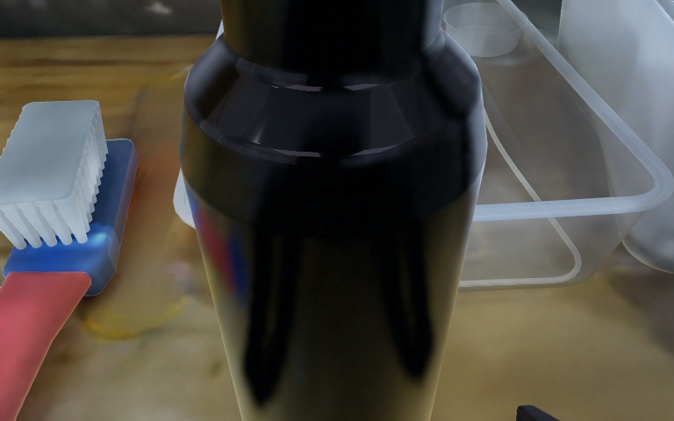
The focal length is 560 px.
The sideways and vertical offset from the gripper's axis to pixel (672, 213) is 3.6 inches to the right and 1.1 inches up.
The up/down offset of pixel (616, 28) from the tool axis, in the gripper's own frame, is 3.0 inches up.
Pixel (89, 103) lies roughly 6.0 inches from the fingertips.
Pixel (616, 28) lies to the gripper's right.
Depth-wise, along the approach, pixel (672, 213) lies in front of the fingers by 2.1 inches.
